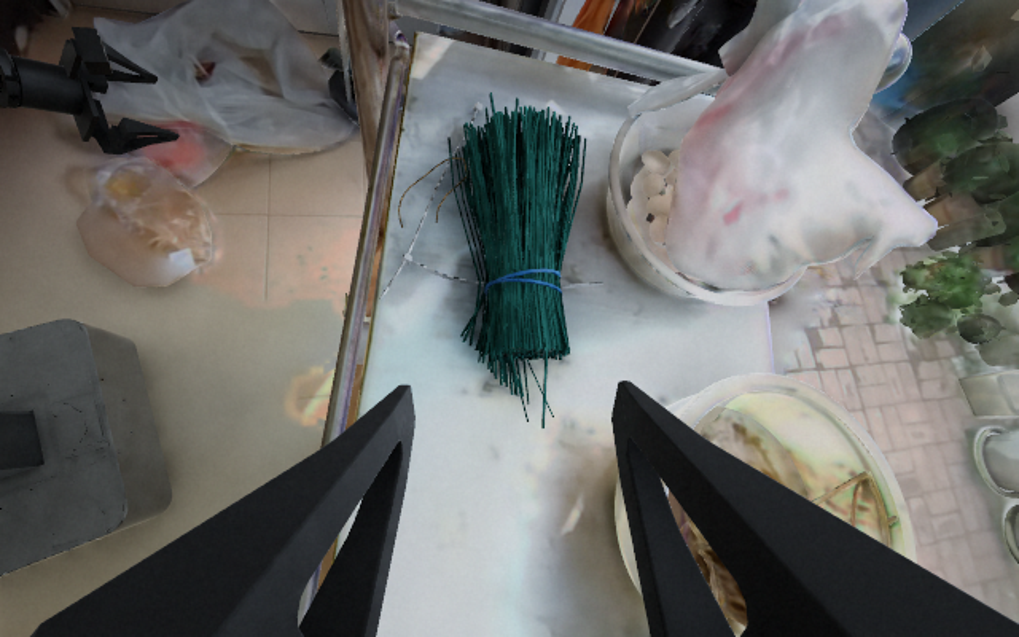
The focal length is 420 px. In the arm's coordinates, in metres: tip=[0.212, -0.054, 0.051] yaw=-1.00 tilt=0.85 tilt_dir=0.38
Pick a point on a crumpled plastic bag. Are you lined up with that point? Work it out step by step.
Crumpled plastic bag: at (774, 153)
Going straight down, the gripper lands at: (462, 413)
Error right in the picture ≈ 0.122 m
Error up in the picture ≈ 0.113 m
Picture right, in the arm's axes = (cos(yaw), sin(yaw)) = (cos(-1.00), sin(-1.00)) = (0.540, -0.841)
Picture up, in the arm's axes = (-sin(yaw), cos(yaw)) = (0.841, 0.540)
Move = error right · picture right + error up · picture up = 0.122 · (0.540, -0.841) + 0.113 · (0.841, 0.540) = (0.161, -0.042) m
Target = tip + move = (0.212, -0.054) + (0.161, -0.042) = (0.373, -0.096) m
Distance to move = √(0.161² + (-0.042)²) = 0.166 m
Lined up (within 0.02 m)? 0.166 ≥ 0.02, so no
